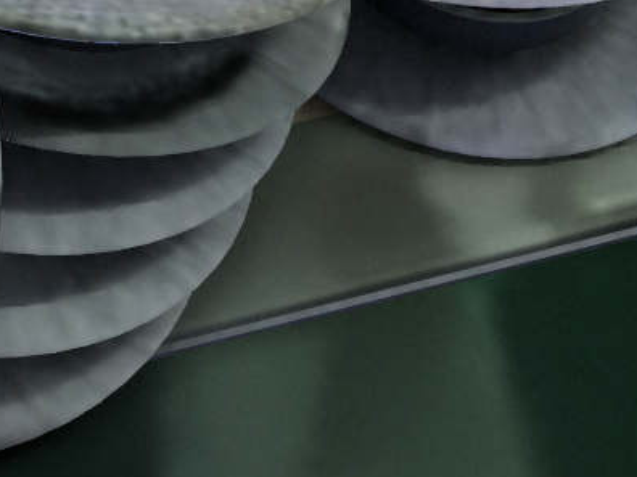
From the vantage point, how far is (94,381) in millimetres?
381

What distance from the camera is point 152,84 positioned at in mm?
366

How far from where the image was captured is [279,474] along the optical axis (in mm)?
388

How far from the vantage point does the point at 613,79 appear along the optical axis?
1.459 ft

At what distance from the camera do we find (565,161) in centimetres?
43.5

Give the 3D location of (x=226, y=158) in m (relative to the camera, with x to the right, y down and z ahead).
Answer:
(-0.018, -0.016, 0.383)

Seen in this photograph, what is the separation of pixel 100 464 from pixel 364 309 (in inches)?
2.67

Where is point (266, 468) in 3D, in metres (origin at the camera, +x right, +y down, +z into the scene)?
(-0.011, 0.046, 0.388)

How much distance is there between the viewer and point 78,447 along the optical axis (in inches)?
15.05

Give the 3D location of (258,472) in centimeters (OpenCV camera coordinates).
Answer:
(-1.2, 4.7, 38.7)

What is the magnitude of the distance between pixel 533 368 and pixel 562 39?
0.271 ft

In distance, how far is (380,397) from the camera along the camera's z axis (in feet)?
1.316

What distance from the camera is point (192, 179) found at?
376 mm

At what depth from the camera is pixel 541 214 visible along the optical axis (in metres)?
0.426
